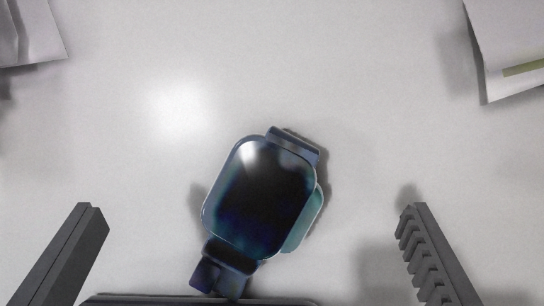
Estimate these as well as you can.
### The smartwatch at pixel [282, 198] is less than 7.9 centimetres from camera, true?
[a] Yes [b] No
b

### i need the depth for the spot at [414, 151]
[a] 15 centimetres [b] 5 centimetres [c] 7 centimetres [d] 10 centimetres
a

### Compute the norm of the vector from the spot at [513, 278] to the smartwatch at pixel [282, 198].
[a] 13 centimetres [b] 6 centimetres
a

